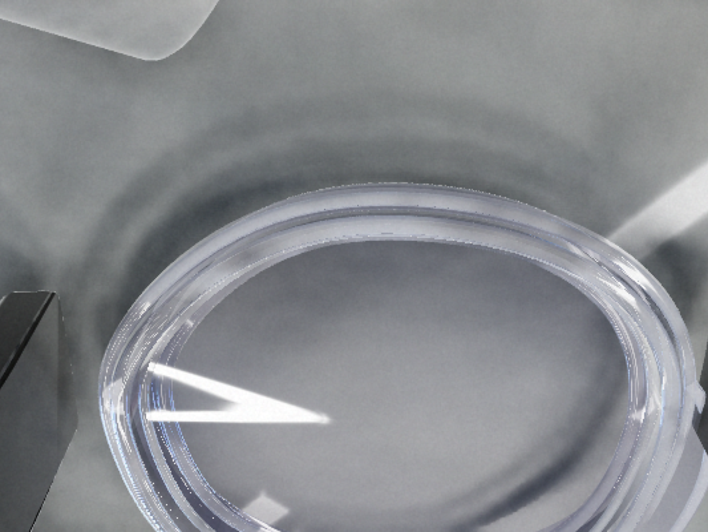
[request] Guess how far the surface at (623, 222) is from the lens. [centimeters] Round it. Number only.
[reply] 12
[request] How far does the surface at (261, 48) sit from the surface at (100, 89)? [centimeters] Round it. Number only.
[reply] 2
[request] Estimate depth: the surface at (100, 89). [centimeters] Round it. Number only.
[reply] 11
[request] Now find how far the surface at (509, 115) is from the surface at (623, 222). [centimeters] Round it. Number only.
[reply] 2
